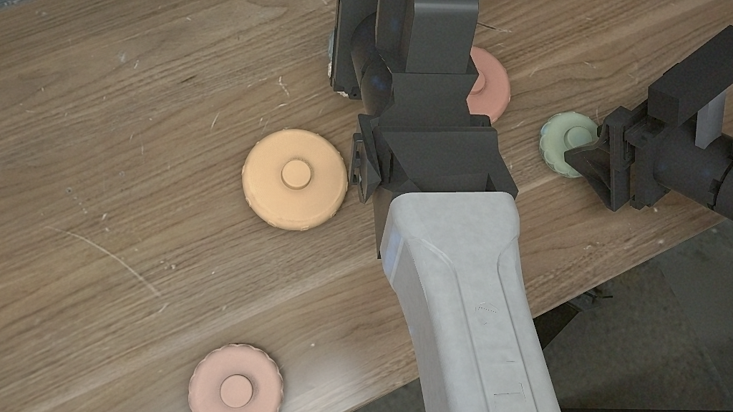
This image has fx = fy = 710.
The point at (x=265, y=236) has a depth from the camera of 63.1 cm.
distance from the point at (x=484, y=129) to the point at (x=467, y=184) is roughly 4.0 cm
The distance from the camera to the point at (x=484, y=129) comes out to 39.7 cm.
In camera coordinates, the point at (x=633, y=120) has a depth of 56.0 cm.
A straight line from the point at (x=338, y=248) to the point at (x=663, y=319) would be 121.5 cm long.
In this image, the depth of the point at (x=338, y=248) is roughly 63.9 cm.
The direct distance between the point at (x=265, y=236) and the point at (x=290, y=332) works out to 8.7 cm.
